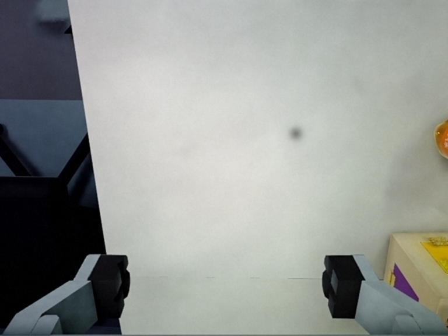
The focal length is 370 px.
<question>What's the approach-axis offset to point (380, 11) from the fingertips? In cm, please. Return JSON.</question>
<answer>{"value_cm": 32.9}</answer>
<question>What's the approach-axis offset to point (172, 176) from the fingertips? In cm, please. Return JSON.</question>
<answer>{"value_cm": 32.9}</answer>
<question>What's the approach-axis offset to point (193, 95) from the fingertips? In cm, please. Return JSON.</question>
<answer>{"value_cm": 33.1}</answer>
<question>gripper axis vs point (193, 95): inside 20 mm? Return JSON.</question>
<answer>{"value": false}</answer>
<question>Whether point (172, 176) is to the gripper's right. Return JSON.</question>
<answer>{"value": false}</answer>
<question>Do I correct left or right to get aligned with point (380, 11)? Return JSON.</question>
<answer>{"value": "right"}</answer>
